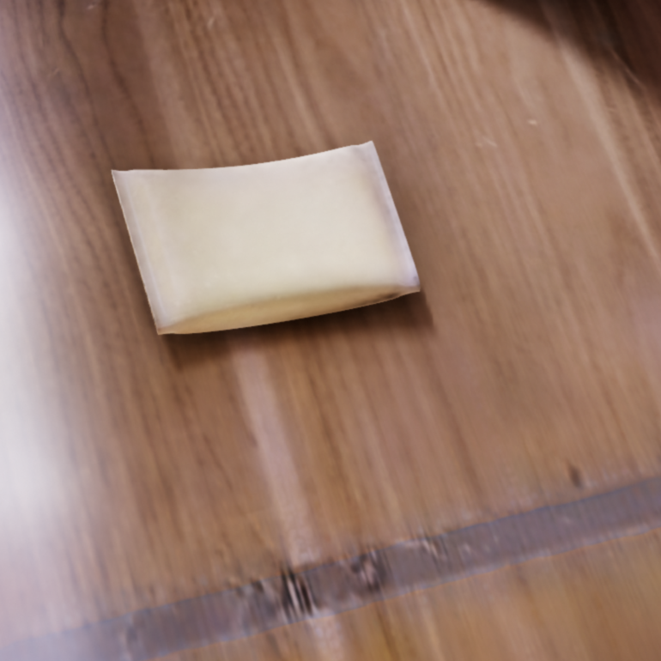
Lengthwise, the small cream-coloured packet @ [295, 238] comes in at around 106 millimetres.
The small cream-coloured packet @ [295, 238] sits 609 millimetres from the camera.
The span of the small cream-coloured packet @ [295, 238] from edge to edge is 67 millimetres.
